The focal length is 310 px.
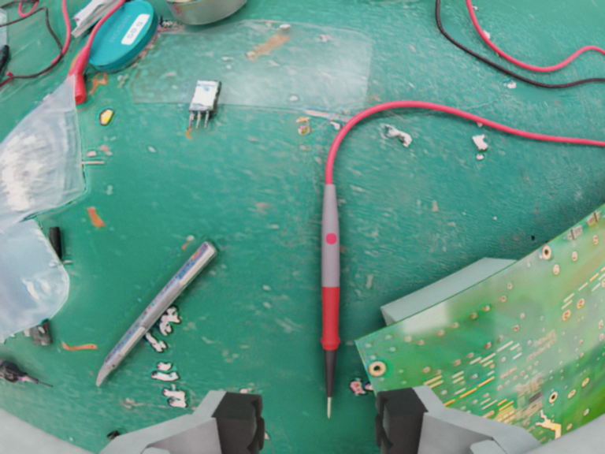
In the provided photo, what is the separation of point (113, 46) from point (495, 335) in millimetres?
308

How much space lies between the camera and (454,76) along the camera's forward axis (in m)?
0.17

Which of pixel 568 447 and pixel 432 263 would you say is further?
pixel 432 263

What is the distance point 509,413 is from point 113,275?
25.5 cm

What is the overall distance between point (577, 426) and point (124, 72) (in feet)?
1.35

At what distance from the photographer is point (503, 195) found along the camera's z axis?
166mm

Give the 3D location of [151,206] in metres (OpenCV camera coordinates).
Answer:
(-0.093, -0.012, 0.174)

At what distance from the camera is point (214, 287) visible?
170 millimetres

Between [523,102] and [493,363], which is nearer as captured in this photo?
[493,363]

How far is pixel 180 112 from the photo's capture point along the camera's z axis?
0.578 feet

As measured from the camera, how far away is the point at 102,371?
0.17 meters

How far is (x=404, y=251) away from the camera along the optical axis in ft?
0.55

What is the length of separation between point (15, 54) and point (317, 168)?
358 millimetres

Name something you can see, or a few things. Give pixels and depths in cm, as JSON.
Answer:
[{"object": "multimeter probe", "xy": [328, 314], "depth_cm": 15.7}, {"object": "clear plastic sheet", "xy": [313, 65], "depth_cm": 17.2}, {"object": "red probe cord", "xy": [328, 165], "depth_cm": 16.5}, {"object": "black probe cord", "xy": [443, 32], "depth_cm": 17.1}]

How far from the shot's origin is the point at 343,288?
0.549 ft

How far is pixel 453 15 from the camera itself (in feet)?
0.57

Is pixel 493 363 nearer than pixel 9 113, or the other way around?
pixel 493 363

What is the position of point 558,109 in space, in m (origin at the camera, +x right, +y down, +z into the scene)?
(0.198, -0.091, 0.167)
